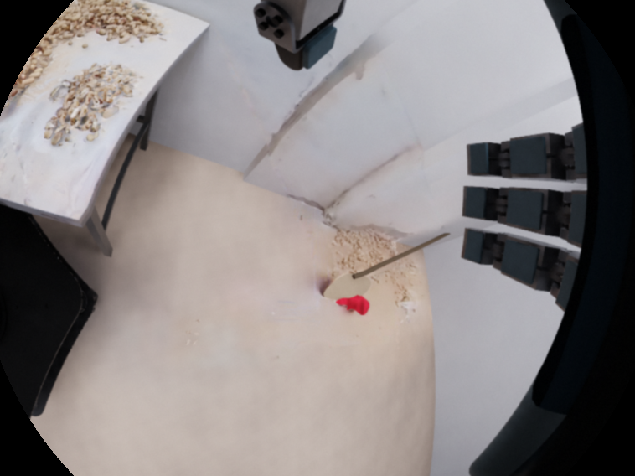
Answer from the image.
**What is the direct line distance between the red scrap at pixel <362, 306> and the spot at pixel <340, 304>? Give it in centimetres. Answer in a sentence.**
From the red scrap at pixel <362, 306> to the spot at pixel <340, 304> it is 23.0cm.

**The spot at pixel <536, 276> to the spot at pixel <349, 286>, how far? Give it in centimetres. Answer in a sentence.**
The 3D distance between the spot at pixel <536, 276> and the spot at pixel <349, 286> comes to 161.6cm.

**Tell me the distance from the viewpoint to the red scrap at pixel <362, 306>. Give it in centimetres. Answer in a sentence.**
The red scrap at pixel <362, 306> is at a depth of 170.9cm.

